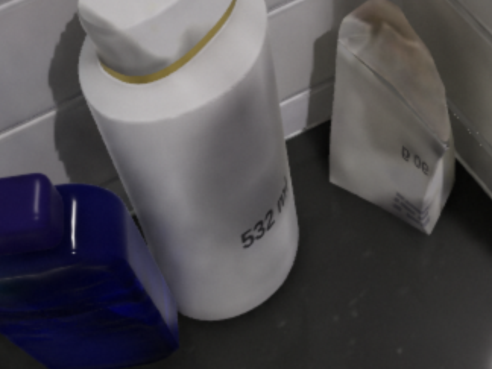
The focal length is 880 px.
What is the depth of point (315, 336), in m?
0.437
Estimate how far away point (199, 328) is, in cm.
44.9
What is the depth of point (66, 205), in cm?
31.9
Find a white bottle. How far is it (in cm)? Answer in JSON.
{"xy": [213, 114], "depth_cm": 31.9}
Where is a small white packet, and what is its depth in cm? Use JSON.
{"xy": [413, 169], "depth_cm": 43.2}
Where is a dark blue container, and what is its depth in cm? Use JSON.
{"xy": [125, 313], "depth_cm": 36.3}
